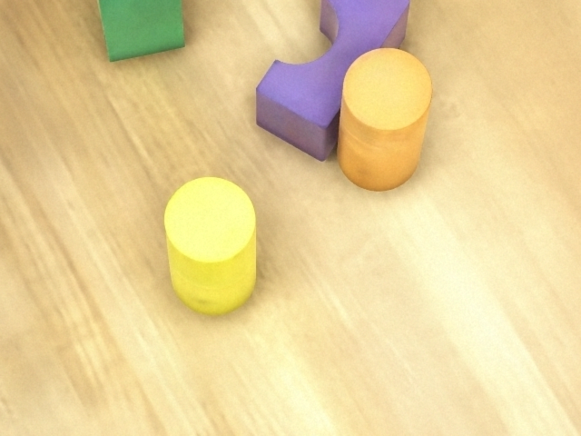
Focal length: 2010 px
Along the camera's viewing axis, the yellow cylinder @ [210, 255] is 33 inches out.
Along the camera's viewing axis, the spot at pixel [493, 209] is 36 inches out.
Along the camera's viewing axis, the spot at pixel [129, 401] is 35 inches out.
